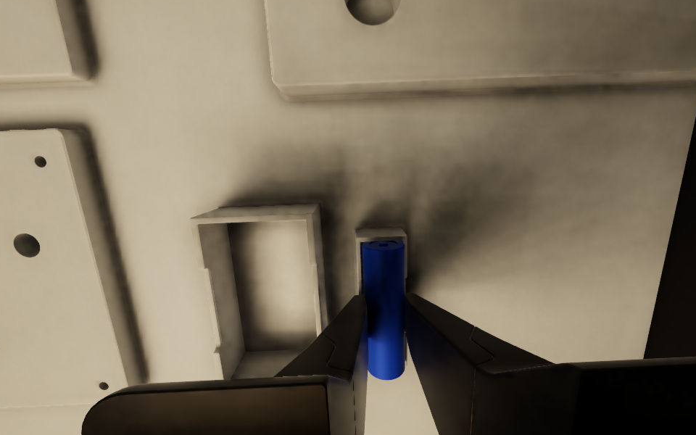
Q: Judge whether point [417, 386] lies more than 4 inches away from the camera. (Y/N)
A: Y
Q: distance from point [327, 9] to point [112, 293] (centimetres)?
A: About 12.8 centimetres apart.
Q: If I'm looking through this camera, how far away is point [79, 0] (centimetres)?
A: 9.3 centimetres, roughly.
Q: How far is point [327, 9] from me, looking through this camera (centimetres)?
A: Looks like 8.1 centimetres.
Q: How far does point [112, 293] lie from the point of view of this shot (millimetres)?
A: Roughly 108 millimetres from the viewpoint.
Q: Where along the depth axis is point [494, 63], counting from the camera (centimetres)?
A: Depth: 8.3 centimetres.
